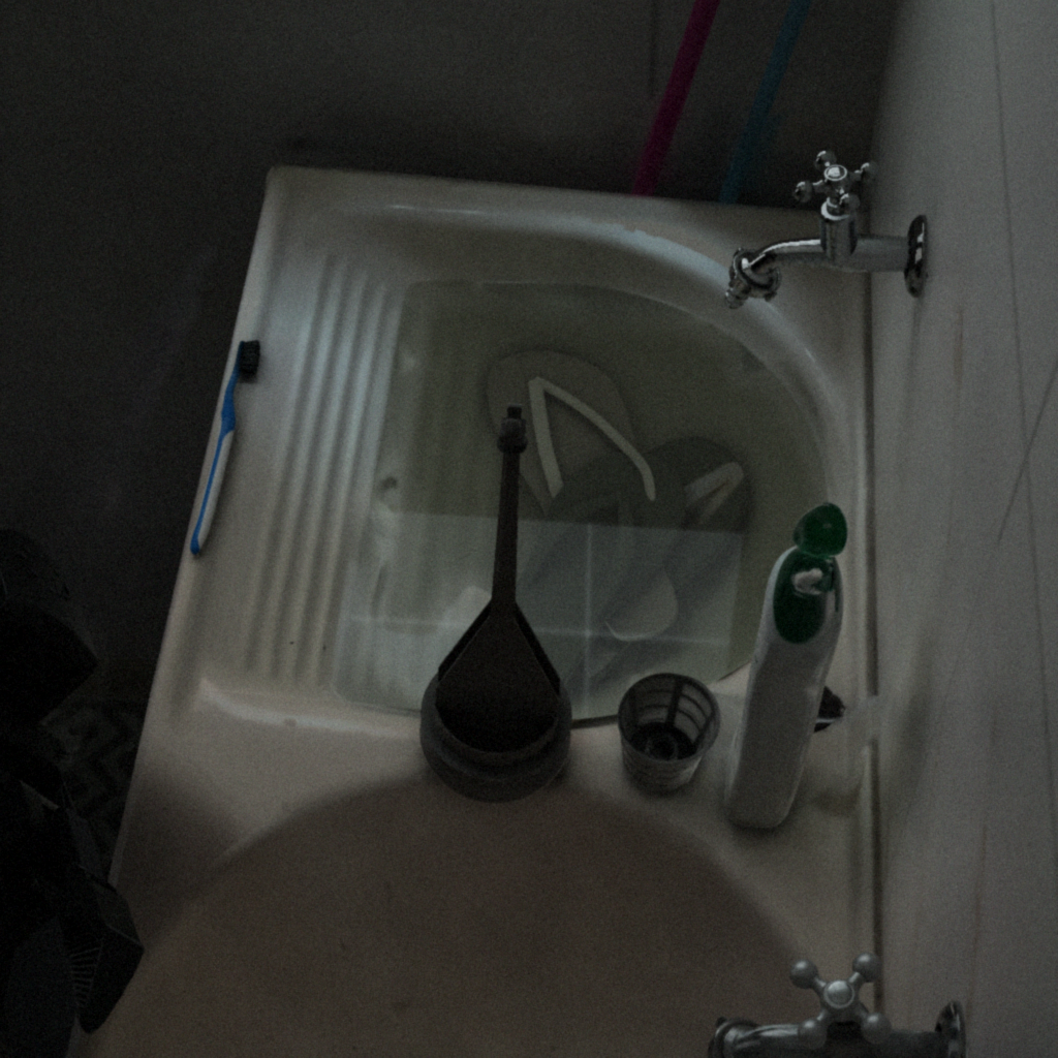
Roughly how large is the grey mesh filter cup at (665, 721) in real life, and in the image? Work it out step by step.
Physical size ~ 7.7 cm
Edges: (631, 777), (693, 678)
Size in the image = sqrt((693 - 631)**2 + (777 - 678)**2) = 117 px
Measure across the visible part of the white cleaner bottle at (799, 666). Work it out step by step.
Physical size ~ 4.5 cm
Edges: (753, 656), (828, 673)
Size in the image = sqrt((828 - 753)**2 + (673 - 656)**2) = 77 px
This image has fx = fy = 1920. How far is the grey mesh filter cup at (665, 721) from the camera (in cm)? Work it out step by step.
Depth = focal length * physical size / size in the image = 1920 * 7.7 / 117 = 126.4 cm
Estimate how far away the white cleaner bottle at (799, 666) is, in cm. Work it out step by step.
Depth = focal length * physical size / size in the image = 1920 * 4.5 / 77 = 112.2 cm
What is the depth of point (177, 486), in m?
2.021
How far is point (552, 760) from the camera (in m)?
1.229
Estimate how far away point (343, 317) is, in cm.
151.0
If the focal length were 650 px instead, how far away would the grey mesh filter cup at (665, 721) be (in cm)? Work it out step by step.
Depth = focal length * physical size / size in the image = 650 * 7.7 / 117 = 42.8 cm
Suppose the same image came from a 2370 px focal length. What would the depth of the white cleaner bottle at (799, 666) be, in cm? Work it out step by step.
Depth = focal length * physical size / size in the image = 2370 * 4.5 / 77 = 138.5 cm
